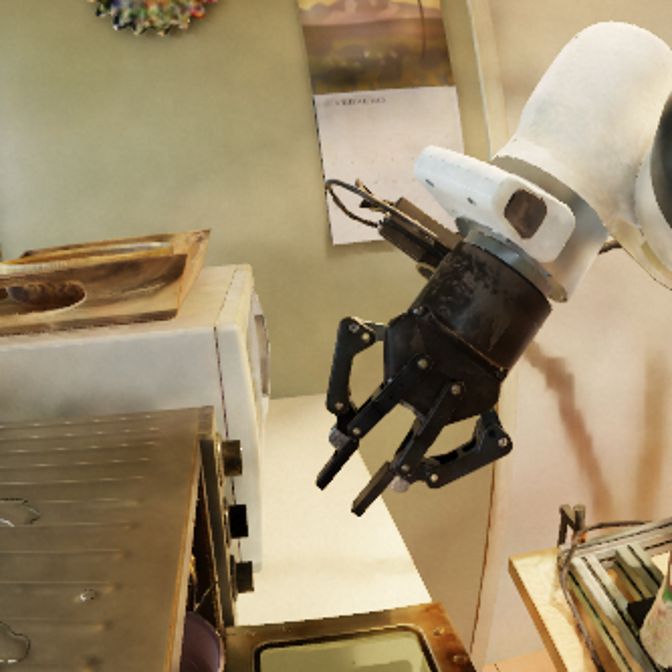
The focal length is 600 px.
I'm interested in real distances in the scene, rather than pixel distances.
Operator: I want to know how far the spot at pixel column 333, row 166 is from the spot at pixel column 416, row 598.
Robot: 824 mm
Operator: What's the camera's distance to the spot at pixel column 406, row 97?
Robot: 1143 mm
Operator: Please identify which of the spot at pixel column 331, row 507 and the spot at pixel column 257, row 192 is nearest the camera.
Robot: The spot at pixel column 331, row 507
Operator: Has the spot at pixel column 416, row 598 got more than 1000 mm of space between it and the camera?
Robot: Nope
